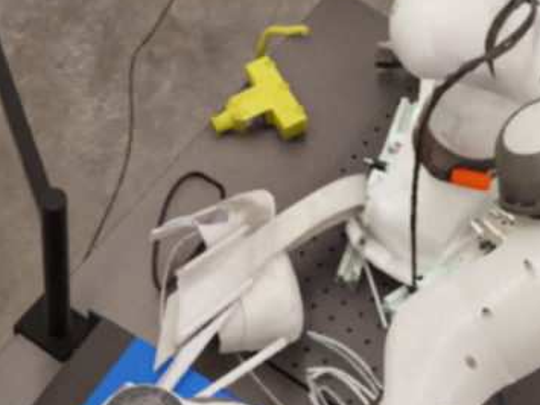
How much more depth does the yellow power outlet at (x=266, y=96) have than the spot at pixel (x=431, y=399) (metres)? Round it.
0.7
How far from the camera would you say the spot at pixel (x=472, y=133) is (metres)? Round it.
1.9
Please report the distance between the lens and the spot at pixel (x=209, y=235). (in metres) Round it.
2.0
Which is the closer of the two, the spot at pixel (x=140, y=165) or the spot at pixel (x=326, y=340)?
spot at pixel (x=326, y=340)
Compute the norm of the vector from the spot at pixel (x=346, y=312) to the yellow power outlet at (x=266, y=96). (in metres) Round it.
0.3
